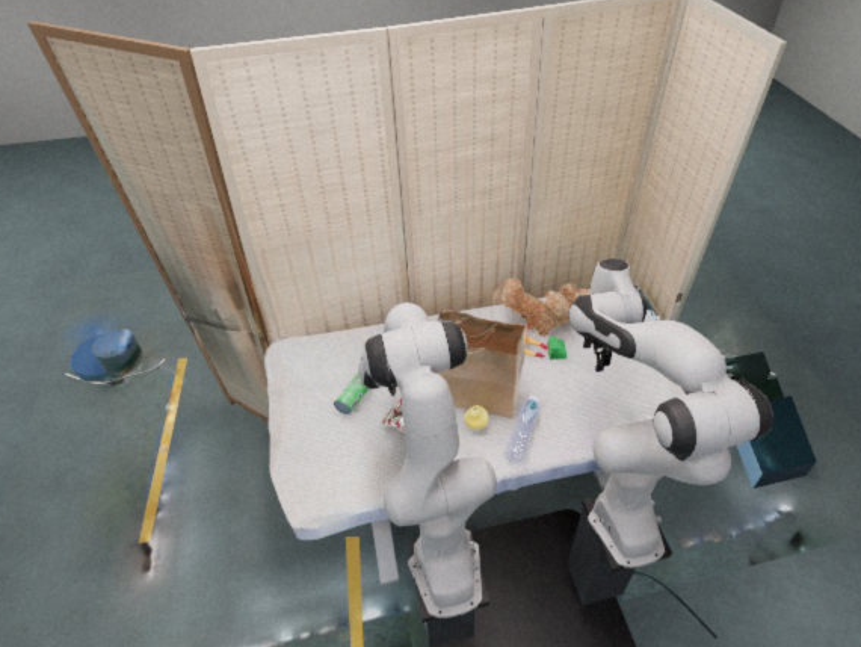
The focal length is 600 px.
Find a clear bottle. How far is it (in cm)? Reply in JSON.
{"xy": [529, 407], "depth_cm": 187.1}
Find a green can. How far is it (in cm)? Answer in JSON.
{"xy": [351, 396], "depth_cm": 189.0}
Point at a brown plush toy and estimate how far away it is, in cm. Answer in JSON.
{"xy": [530, 310], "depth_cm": 211.2}
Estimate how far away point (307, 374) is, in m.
2.03
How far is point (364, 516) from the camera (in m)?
1.70
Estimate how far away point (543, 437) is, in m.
1.86
